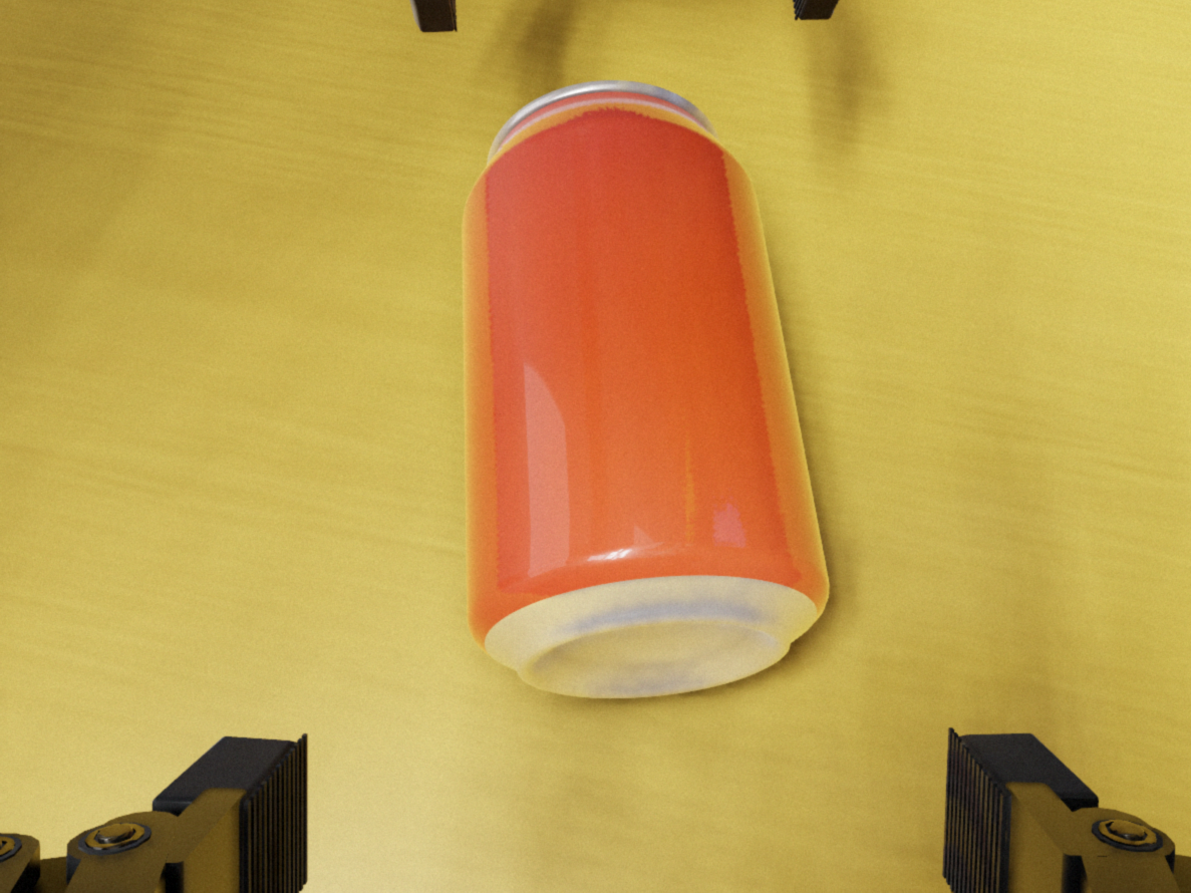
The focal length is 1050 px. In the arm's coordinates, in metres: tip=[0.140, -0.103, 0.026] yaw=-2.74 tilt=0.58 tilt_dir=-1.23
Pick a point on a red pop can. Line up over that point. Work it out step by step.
Red pop can: at (622, 526)
Going straight down, the gripper lands at: (613, 876)
Gap right in the picture ≈ -0.001 m
Gap up in the picture ≈ 0.045 m
Picture right, in the arm's axes = (cos(yaw), sin(yaw)) = (cos(-2.74), sin(-2.74)) = (-0.920, -0.391)
Picture up, in the arm's axes = (-sin(yaw), cos(yaw)) = (0.391, -0.920)
Move = gap right × picture right + gap up × picture up = -0.001 × (-0.920, -0.391) + 0.045 × (0.391, -0.920) = (0.019, -0.041) m
Goal = tip + move = (0.140, -0.103) + (0.019, -0.041) = (0.159, -0.144) m
Length of the move = √(0.019² + (-0.041)²) = 0.045 m
Lined up before moving (within 0.02 m)? 0.045 ≥ 0.02, so no
